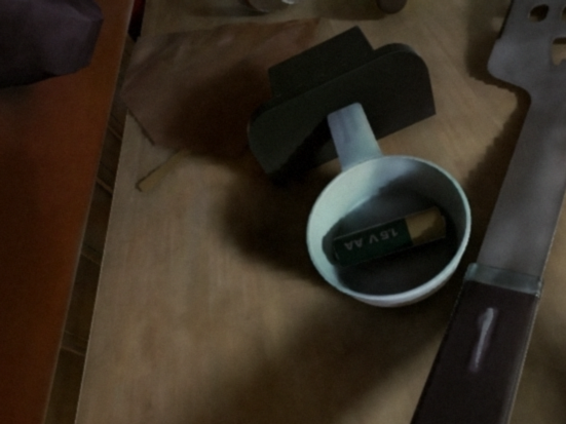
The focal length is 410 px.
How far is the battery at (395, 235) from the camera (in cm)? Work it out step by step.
Physical size ≈ 4.9 cm
Opposite edges: (336, 254), (444, 220)
Size in pixels = √((444 - 336)² + (254 - 220)²) = 113 px
Depth = focal length × physical size / size in pixels = 410 × 4.9 / 113 = 17.8 cm
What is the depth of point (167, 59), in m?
0.39
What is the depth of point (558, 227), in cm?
17.6
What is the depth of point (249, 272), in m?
0.22
